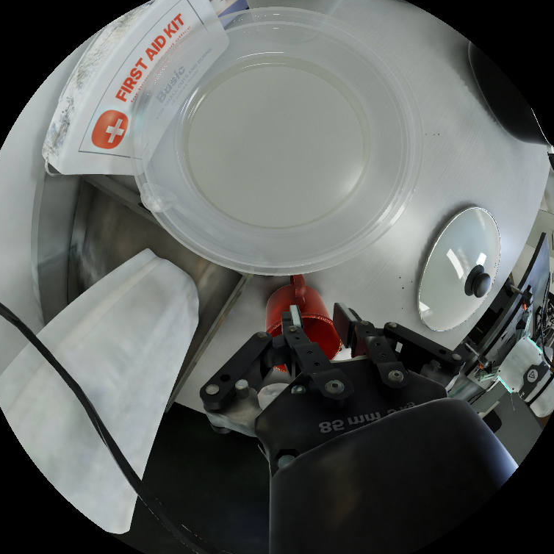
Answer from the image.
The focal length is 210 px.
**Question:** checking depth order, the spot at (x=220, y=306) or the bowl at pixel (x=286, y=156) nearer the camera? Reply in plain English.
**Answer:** The bowl at pixel (x=286, y=156) is nearer the lens.

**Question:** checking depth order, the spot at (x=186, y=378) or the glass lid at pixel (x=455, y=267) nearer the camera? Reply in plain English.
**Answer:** The glass lid at pixel (x=455, y=267) is nearer the lens.

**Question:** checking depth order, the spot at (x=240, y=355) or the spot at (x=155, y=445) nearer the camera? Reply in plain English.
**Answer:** The spot at (x=240, y=355) is nearer the lens.

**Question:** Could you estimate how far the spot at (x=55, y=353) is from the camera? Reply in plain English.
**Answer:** Roughly 0.08 meters from the viewpoint.

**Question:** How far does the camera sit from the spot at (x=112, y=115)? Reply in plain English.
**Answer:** Maybe 0.10 meters.

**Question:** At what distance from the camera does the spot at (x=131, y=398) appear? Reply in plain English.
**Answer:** Maybe 0.11 meters.

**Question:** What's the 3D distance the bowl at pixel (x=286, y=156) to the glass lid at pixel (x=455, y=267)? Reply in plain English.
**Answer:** Estimated: 0.29 meters.

